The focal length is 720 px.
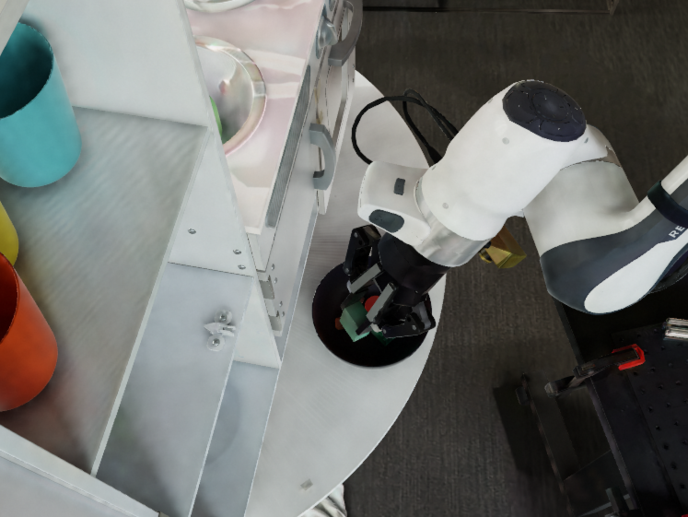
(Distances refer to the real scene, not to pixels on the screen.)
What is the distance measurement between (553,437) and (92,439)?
4.634 feet

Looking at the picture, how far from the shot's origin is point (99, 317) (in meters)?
0.430

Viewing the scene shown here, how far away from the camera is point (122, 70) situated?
457mm

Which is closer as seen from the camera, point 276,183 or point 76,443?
point 76,443

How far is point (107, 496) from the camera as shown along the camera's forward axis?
41.3 centimetres

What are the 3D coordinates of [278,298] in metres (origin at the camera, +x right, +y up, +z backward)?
(-0.074, -0.045, -0.816)

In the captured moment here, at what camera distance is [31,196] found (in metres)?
0.469

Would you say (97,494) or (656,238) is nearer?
(97,494)

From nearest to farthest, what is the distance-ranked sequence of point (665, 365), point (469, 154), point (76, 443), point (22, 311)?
point (22, 311) < point (76, 443) < point (469, 154) < point (665, 365)

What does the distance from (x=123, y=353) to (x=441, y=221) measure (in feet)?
1.048

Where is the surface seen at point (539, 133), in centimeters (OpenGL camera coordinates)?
(15.2, 9.8, -55.9)

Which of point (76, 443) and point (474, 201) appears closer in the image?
point (76, 443)

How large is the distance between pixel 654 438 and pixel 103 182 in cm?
78.4

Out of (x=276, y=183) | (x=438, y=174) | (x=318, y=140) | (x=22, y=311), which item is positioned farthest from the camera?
(x=318, y=140)

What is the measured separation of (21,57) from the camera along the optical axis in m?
0.448

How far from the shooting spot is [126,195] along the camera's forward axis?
0.469 m

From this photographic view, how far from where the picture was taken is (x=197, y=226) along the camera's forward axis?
0.633 metres

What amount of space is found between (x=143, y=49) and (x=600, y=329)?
2.610 ft

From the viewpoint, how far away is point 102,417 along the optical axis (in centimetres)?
40.3

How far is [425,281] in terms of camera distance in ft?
2.336

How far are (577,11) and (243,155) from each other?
202.5cm

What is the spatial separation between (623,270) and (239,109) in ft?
1.347

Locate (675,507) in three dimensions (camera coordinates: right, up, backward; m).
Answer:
(0.421, -0.316, -0.909)
